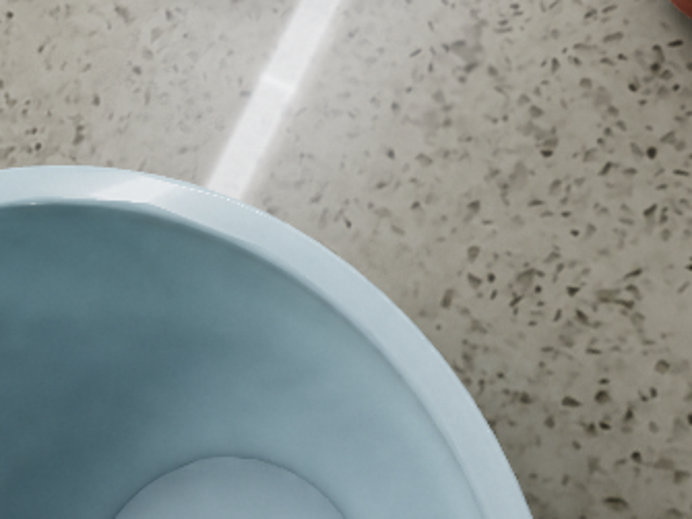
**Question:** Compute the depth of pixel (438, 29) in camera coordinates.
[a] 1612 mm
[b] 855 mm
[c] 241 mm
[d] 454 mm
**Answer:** [c]

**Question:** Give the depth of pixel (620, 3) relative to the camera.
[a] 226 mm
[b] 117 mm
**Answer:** [a]

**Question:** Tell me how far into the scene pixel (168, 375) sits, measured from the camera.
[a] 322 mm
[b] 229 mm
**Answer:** [b]

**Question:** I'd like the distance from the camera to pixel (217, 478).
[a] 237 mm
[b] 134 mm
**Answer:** [a]

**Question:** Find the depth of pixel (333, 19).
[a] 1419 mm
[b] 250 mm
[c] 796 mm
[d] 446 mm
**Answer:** [b]

